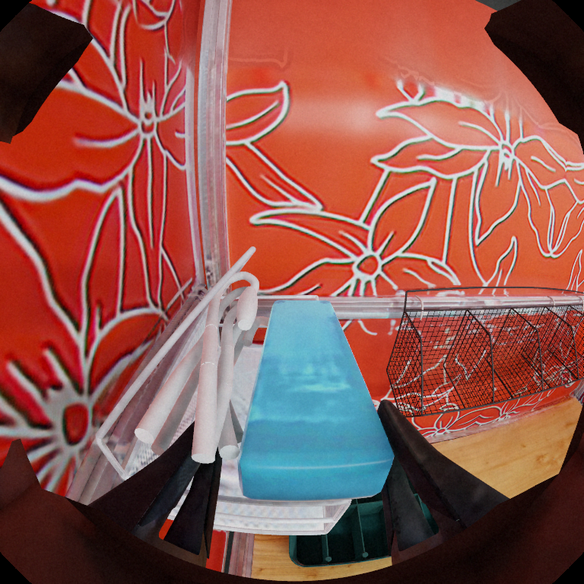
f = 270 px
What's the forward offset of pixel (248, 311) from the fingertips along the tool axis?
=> 3.2 inches.
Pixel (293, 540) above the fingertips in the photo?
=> No.
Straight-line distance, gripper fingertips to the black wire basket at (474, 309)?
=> 15.5 inches.
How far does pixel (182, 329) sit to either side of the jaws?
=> Left 2.4 inches.
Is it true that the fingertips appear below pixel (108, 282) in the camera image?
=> Yes.
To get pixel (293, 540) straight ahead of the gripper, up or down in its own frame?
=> Down.
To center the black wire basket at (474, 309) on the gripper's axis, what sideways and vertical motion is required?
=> Right 11.4 inches; down 4.2 inches.
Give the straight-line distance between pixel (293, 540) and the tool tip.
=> 17.3 inches.
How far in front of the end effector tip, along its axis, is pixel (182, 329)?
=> 2.0 inches.
